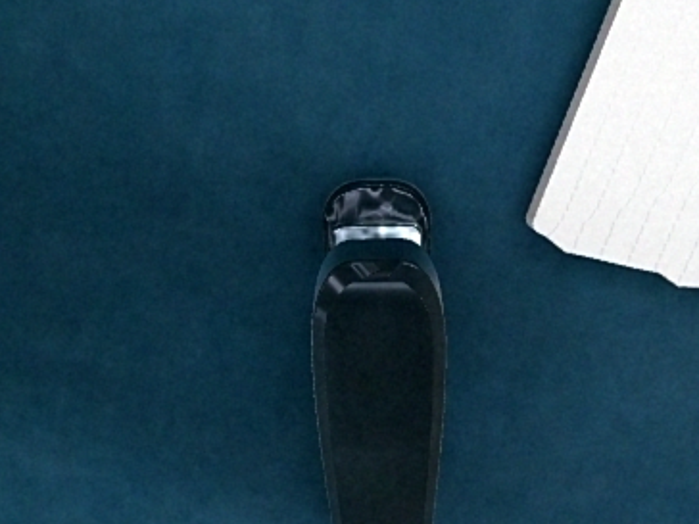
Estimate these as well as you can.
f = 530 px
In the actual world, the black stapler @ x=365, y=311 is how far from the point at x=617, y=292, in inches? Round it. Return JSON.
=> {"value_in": 4}
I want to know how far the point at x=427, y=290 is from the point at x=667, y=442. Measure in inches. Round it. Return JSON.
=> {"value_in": 5}
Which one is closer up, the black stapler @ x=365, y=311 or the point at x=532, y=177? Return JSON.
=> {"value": "black stapler @ x=365, y=311"}
